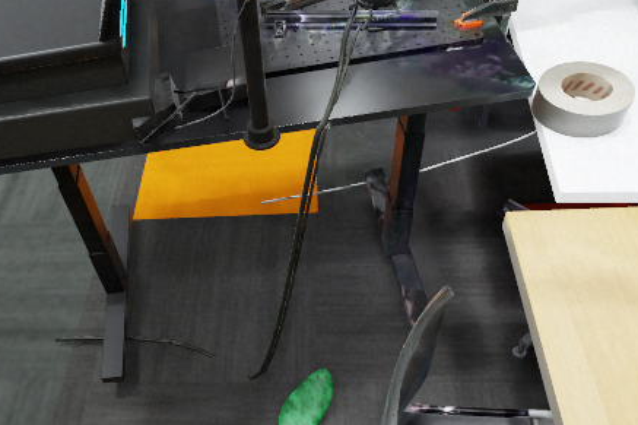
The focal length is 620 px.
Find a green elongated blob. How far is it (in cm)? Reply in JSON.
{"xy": [314, 389], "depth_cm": 156.8}
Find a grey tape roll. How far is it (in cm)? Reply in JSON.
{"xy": [608, 81], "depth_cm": 103.3}
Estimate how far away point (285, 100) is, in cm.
105.5
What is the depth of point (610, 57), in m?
1.15
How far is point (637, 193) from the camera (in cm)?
94.4
